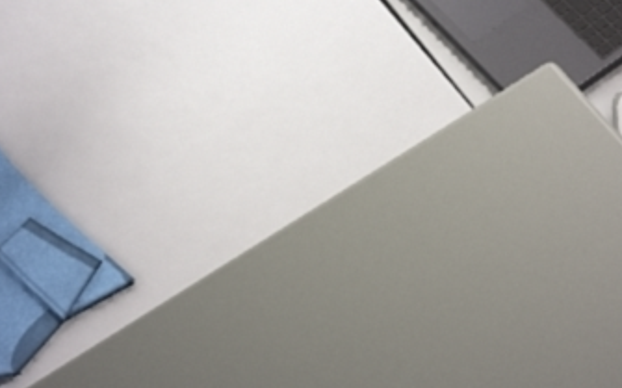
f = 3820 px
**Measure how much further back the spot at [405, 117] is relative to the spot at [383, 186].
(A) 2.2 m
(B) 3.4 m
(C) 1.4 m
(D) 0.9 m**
C

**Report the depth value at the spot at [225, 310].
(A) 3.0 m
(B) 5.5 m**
A

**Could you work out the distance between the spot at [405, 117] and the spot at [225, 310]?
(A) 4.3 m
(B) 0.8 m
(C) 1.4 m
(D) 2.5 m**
C

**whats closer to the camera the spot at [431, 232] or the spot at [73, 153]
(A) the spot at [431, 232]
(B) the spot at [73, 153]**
A

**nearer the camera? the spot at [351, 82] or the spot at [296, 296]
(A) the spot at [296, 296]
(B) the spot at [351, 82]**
A

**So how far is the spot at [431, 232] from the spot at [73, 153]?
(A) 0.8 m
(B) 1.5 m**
B

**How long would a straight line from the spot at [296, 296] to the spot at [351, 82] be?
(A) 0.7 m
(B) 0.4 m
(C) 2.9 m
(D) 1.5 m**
D

